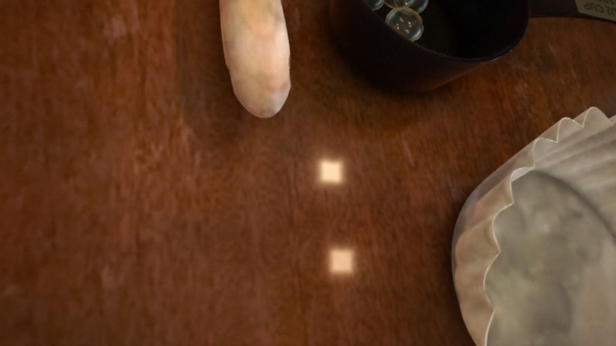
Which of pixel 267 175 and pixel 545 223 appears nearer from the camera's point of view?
pixel 267 175

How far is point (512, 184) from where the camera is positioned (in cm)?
19.2

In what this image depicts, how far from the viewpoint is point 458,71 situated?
0.545 feet

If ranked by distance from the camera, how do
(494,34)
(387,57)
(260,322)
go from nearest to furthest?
(260,322) < (387,57) < (494,34)

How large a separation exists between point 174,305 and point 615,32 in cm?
29.7

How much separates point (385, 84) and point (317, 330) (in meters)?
0.110

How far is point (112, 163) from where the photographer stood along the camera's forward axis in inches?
5.65

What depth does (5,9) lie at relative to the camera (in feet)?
0.488

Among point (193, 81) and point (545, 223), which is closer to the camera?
point (193, 81)

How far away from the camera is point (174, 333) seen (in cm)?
13.3

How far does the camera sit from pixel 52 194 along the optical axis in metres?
0.135

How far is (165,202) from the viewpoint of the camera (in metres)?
0.145

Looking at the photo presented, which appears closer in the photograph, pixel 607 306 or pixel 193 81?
pixel 193 81

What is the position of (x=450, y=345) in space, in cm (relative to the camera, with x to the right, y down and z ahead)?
(5.6, 6.8, 16.0)

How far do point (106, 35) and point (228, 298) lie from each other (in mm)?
110

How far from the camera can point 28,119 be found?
14.0cm

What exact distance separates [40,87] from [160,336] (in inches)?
3.81

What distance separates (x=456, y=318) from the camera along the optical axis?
0.165 metres

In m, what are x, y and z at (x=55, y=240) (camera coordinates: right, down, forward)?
(-0.082, 0.022, 0.131)

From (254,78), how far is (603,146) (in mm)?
150

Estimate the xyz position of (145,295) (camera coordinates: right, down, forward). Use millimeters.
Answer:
(-54, 41, 134)

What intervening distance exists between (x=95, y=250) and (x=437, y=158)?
0.470 ft

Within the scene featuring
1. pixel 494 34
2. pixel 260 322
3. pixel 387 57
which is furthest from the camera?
pixel 494 34
